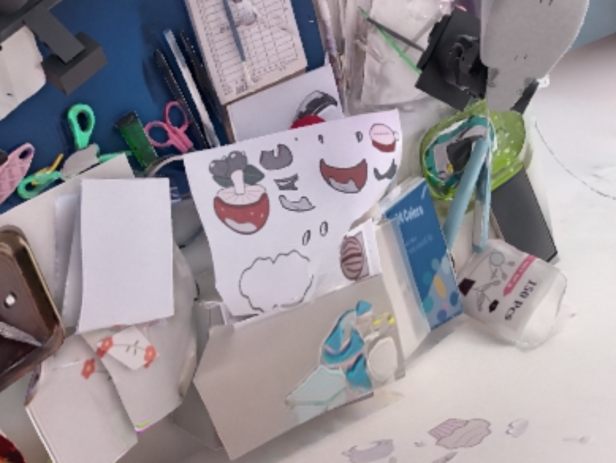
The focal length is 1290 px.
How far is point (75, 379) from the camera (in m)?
1.325
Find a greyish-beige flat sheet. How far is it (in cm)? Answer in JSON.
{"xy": [236, 376], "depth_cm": 139.9}
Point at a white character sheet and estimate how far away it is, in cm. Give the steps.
Position in the image: (247, 216)
Opposite edges: (289, 130), (323, 280)
Span in the image = √((323 − 289)² + (280 − 130)²) = 154 px
True span ≈ 17.4 cm
Distance from the camera = focal length × true span / span in the image = 1290 × 17.4 / 154 = 145.8 cm
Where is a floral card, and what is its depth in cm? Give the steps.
Position in the image: (159, 384)
Opposite edges: (105, 366), (194, 314)
Span in the image = √((194 − 105)² + (366 − 314)²) = 103 px
True span ≈ 11.4 cm
Distance from the camera = focal length × true span / span in the image = 1290 × 11.4 / 103 = 142.8 cm
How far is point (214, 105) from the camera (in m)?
1.455
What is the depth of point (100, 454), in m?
1.338
